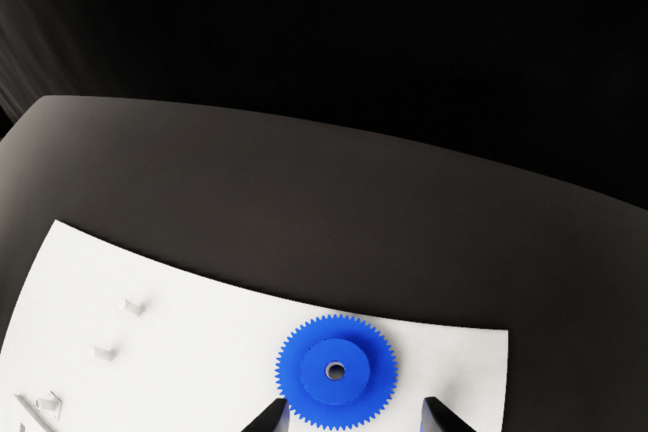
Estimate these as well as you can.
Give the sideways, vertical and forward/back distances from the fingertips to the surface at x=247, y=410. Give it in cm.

left 5.7, down 3.7, forward 3.0

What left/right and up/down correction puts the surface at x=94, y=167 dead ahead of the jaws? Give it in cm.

left 26.9, up 9.4

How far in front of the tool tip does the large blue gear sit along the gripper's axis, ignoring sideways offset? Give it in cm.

2.8

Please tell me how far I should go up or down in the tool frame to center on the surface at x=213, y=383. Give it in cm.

down 2.8

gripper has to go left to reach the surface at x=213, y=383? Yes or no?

Yes

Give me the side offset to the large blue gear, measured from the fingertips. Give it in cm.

left 0.4

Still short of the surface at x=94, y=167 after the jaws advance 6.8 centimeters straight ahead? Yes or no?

Yes

